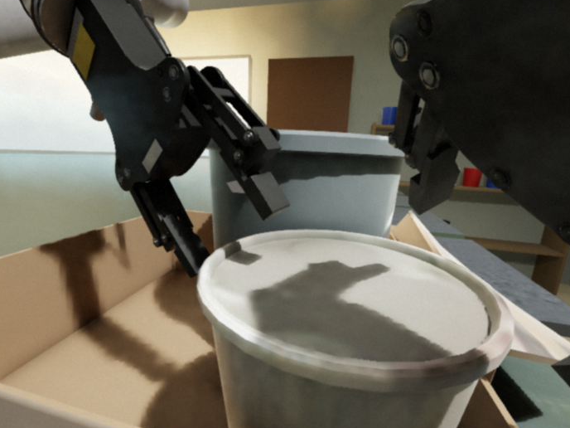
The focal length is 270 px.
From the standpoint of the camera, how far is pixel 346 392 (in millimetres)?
71

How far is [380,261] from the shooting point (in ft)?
0.48

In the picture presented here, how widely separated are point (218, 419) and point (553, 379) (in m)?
0.32

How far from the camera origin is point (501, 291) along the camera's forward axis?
438 millimetres

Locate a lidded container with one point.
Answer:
(288, 362)

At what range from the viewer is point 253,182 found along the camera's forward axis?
11.7cm

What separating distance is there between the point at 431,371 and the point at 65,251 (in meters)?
0.32

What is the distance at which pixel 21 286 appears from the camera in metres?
0.23

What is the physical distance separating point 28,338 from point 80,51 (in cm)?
24.9

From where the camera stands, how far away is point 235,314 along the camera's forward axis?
92 mm

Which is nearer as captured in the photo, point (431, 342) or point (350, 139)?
point (431, 342)

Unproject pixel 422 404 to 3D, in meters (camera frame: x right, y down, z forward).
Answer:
(0.037, 0.051, 0.073)

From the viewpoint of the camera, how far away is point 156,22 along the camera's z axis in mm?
398

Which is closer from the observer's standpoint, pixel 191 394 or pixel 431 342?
pixel 431 342

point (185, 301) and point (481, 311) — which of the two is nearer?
point (481, 311)

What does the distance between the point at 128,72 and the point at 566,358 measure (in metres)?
0.20

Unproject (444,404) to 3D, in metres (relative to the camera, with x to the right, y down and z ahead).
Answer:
(0.045, 0.054, 0.076)

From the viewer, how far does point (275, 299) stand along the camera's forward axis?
0.10m
